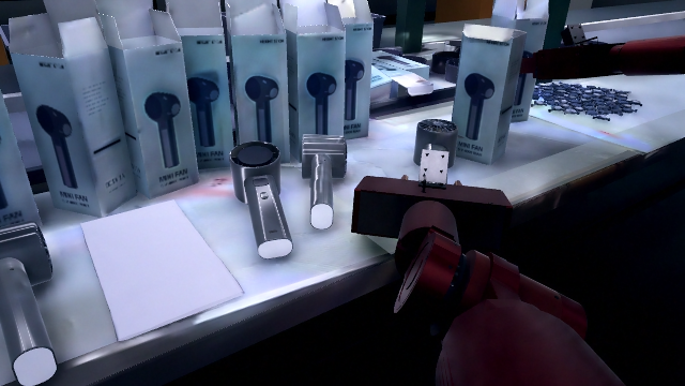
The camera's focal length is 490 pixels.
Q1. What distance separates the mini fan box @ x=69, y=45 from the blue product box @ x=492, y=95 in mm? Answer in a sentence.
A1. The actual distance between the mini fan box @ x=69, y=45 and the blue product box @ x=492, y=95 is close to 512 millimetres.

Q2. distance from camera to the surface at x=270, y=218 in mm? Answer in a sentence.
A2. From the viewpoint of this photo, the surface at x=270, y=218 is 503 millimetres away.

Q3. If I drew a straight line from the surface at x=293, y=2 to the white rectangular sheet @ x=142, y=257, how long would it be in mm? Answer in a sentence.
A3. A string stretched from the surface at x=293, y=2 to the white rectangular sheet @ x=142, y=257 would measure 397 millimetres.

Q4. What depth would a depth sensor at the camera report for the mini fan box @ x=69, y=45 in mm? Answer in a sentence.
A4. The mini fan box @ x=69, y=45 appears at a camera distance of 479 millimetres.

